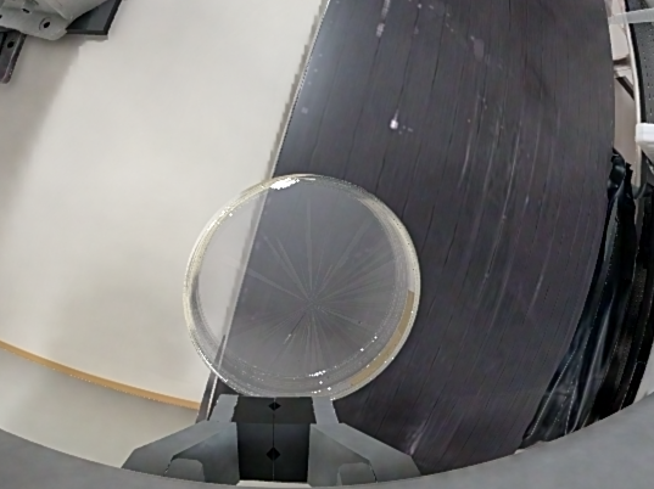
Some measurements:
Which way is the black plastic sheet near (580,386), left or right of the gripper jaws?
Right
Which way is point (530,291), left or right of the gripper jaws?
Right
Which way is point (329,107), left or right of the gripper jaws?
Right
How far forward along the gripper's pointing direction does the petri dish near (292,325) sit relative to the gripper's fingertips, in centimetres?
Roughly 3.7 cm
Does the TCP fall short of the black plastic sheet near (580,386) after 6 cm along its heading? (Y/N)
Y
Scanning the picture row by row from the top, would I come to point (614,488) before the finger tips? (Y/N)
N
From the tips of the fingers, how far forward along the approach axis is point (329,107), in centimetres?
Roughly 4.7 cm
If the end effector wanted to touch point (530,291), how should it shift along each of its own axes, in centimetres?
Right 15.4 cm, up 1.9 cm, forward 8.0 cm
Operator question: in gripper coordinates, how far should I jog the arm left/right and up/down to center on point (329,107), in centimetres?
Right 2.1 cm, up 10.6 cm
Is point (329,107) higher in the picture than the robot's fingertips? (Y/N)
Y
